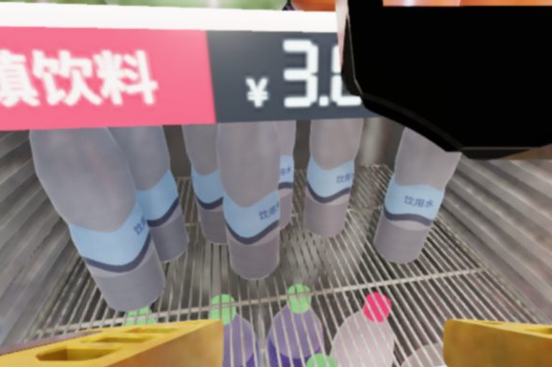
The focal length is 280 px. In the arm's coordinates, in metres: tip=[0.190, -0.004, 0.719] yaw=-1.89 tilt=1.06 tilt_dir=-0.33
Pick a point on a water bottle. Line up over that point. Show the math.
Water bottle: at (108, 230)
Spot straight below the gripper: below the picture
Offset right in the picture ~ -0.152 m
Offset up in the picture ~ 0.118 m
Picture right, in the arm's axes = (cos(yaw), sin(yaw)) = (cos(-1.89), sin(-1.89)) = (-0.314, -0.949)
Picture up, in the arm's axes = (-sin(yaw), cos(yaw)) = (0.949, -0.314)
Move = offset right * picture right + offset up * picture up = -0.152 * (-0.314, -0.949) + 0.118 * (0.949, -0.314) = (0.160, 0.107) m
New position = tip + move = (0.190, -0.004) + (0.160, 0.107) = (0.350, 0.103) m
Length of the move = sqrt(0.160**2 + 0.107**2) = 0.192 m
Lined up before moving (within 0.02 m)? 0.192 >= 0.02, so no
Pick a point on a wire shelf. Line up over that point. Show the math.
Wire shelf: at (252, 301)
Spot straight below the gripper: below the picture
Offset right in the picture ~ -0.046 m
Offset up in the picture ~ 0.133 m
Picture right, in the arm's axes = (cos(yaw), sin(yaw)) = (cos(-1.89), sin(-1.89)) = (-0.314, -0.949)
Picture up, in the arm's axes = (-sin(yaw), cos(yaw)) = (0.949, -0.314)
Move = offset right * picture right + offset up * picture up = -0.046 * (-0.314, -0.949) + 0.133 * (0.949, -0.314) = (0.141, 0.002) m
New position = tip + move = (0.190, -0.004) + (0.141, 0.002) = (0.331, -0.002) m
Length of the move = sqrt(0.141**2 + 0.002**2) = 0.141 m
Lined up before moving (within 0.02 m)? 0.141 >= 0.02, so no
